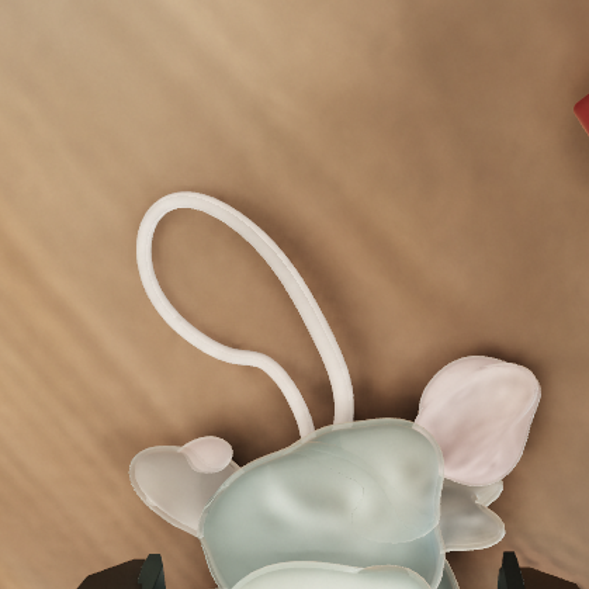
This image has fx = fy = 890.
Query: Which of these is closer to the viewer: the surface at (574, 491) or the surface at (523, 58)?
Result: The surface at (523, 58).
Query: For this image, is the camera closer to the surface at (234, 458) or not, when compared with the surface at (155, 219)?
Result: Nope.
Query: What distance is the surface at (345, 61) from the camera at? Say it as you would aloud.
Result: One hundred twenty-one millimetres.
Query: Any idea how far the surface at (234, 458) is from the surface at (523, 58)? Say it as you would aloud.
Result: Eighty millimetres.
Query: Using depth, how far is the surface at (155, 219) from the surface at (345, 61)? Say it as you would aloud.
Result: Thirty-six millimetres.
Query: How far into the scene is the surface at (304, 377), counting from the camera? Say it as you would aloud.
Result: One hundred forty-four millimetres.
Query: Is the separation between the surface at (18, 295) and the camera under 80 millimetres?
Result: Nope.
